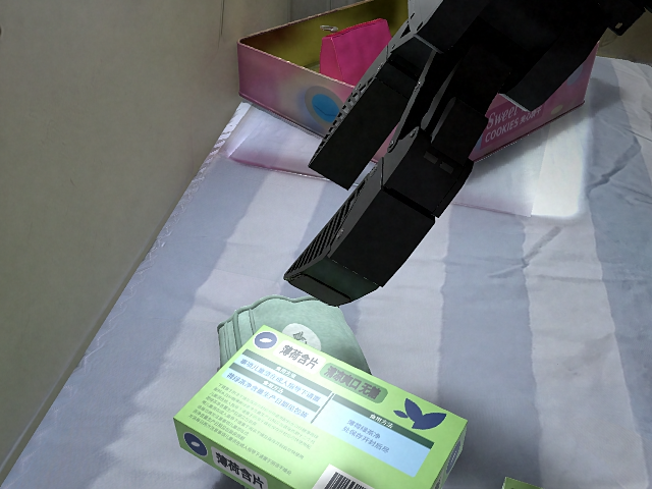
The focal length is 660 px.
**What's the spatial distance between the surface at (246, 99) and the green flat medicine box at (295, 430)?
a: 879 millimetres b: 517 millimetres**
b: 517 millimetres

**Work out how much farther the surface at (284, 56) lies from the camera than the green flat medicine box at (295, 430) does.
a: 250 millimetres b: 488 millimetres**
b: 488 millimetres

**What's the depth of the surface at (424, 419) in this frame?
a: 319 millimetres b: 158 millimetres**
a: 319 millimetres

